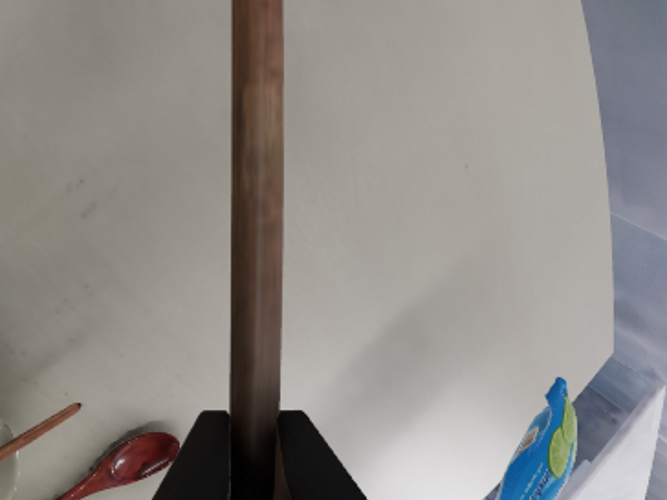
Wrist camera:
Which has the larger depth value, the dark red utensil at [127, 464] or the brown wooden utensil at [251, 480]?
The dark red utensil.
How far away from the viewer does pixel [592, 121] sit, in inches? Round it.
Around 22 inches.
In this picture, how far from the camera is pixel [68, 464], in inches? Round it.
Around 14 inches.
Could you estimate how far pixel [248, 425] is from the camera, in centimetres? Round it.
Around 8 centimetres.
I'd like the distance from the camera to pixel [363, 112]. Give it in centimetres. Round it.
Around 38 centimetres.
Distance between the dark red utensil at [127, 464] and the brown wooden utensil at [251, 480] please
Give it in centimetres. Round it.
Around 33 centimetres.
